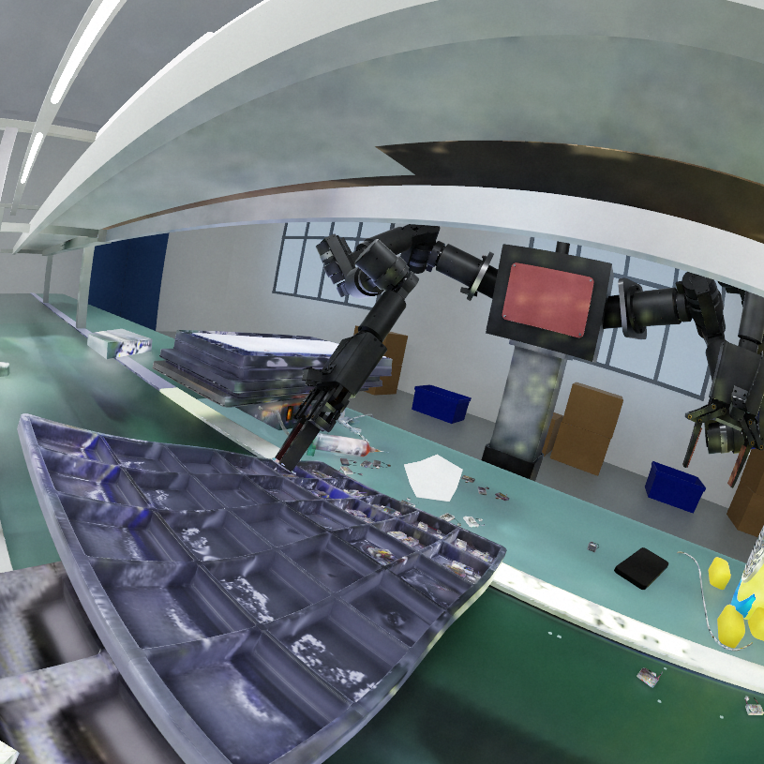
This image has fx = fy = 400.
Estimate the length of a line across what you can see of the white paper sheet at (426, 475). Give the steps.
Physical size ≈ 12.3 cm
Opposite edges: (406, 473), (459, 480)
Size in pixels = √((459 - 406)² + (480 - 473)²) = 53 px
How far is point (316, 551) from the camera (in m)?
0.369
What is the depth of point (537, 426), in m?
1.016
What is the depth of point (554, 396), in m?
1.031
